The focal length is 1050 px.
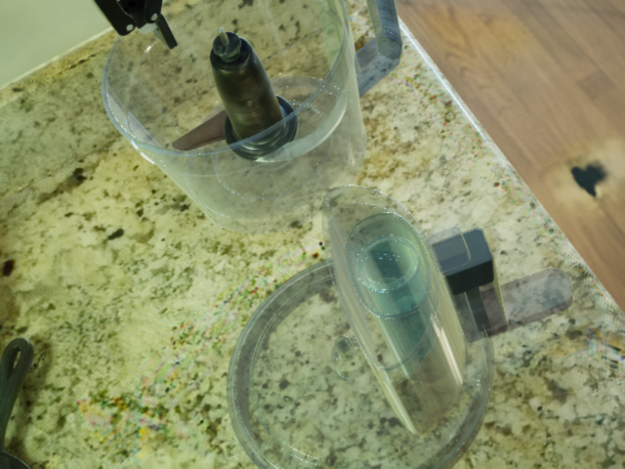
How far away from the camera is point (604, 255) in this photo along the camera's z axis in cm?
182.6

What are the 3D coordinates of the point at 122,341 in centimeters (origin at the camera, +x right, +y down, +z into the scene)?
(-15.8, 8.9, 87.6)

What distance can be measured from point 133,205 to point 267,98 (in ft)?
0.62

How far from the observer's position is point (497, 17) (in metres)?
2.21

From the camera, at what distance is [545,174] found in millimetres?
1954

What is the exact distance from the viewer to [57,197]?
3.251 feet

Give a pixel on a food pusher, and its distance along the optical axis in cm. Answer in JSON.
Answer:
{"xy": [392, 308], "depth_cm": 65.3}

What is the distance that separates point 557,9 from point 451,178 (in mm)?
1421

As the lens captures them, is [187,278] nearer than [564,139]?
Yes

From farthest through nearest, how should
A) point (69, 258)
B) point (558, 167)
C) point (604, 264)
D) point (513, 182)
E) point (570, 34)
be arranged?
point (570, 34) → point (558, 167) → point (604, 264) → point (69, 258) → point (513, 182)

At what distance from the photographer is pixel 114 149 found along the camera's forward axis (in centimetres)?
100.4

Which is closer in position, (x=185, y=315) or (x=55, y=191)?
(x=185, y=315)

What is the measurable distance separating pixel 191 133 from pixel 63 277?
0.17 metres

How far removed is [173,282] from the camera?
0.90 metres

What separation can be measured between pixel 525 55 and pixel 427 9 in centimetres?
26.9

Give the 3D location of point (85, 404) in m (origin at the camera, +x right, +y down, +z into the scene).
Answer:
(-0.184, 0.137, 0.852)

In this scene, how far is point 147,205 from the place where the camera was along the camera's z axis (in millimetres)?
952

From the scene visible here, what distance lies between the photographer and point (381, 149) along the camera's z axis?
2.986 feet
